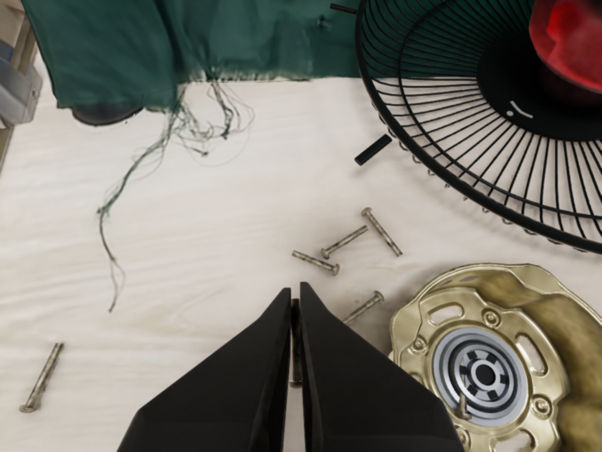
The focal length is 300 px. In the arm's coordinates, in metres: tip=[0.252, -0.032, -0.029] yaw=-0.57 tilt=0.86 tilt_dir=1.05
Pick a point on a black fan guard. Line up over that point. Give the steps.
Black fan guard: at (511, 92)
Where the gripper would land: (301, 312)
Offset right in the picture ~ 0.151 m
Offset up in the picture ~ 0.152 m
Picture right, in the arm's axes = (cos(yaw), sin(yaw)) = (cos(-0.57), sin(-0.57)) = (0.842, -0.540)
Picture up, in the arm's axes = (-sin(yaw), cos(yaw)) = (0.540, 0.842)
Move = offset right * picture right + offset up * picture up = 0.151 * (0.842, -0.540) + 0.152 * (0.540, 0.842) = (0.209, 0.046) m
New position = tip + move = (0.252, -0.032) + (0.209, 0.046) = (0.461, 0.014) m
Length of the move = sqrt(0.209**2 + 0.046**2) = 0.214 m
Lined up already (within 0.02 m)? 0.214 >= 0.02, so no
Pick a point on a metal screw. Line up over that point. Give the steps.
Metal screw: at (366, 210)
Where the gripper would land: (301, 312)
Offset right in the picture ~ 0.040 m
Offset up in the picture ~ 0.059 m
Picture right, in the arm's axes = (cos(yaw), sin(yaw)) = (cos(-0.57), sin(-0.57)) = (0.842, -0.540)
Picture up, in the arm's axes = (-sin(yaw), cos(yaw)) = (0.540, 0.842)
Move = offset right * picture right + offset up * picture up = 0.040 * (0.842, -0.540) + 0.059 * (0.540, 0.842) = (0.066, 0.028) m
New position = tip + move = (0.252, -0.032) + (0.066, 0.028) = (0.318, -0.004) m
Length of the move = sqrt(0.066**2 + 0.028**2) = 0.072 m
Lined up already (within 0.02 m)? 0.072 >= 0.02, so no
